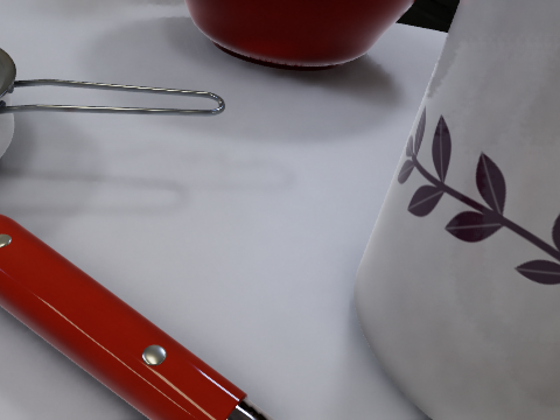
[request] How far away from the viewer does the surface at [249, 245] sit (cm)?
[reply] About 14.1 centimeters
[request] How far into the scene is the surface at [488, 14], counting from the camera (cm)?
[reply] About 7.7 centimeters
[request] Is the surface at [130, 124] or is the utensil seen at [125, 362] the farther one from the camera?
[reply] The surface at [130, 124]
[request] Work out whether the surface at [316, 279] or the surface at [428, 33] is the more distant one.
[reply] The surface at [428, 33]
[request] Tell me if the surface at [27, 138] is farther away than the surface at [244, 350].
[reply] Yep
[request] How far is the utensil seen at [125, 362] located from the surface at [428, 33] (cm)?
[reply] About 37.6 centimeters
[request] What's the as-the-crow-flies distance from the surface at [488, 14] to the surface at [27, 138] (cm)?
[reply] About 15.8 centimeters
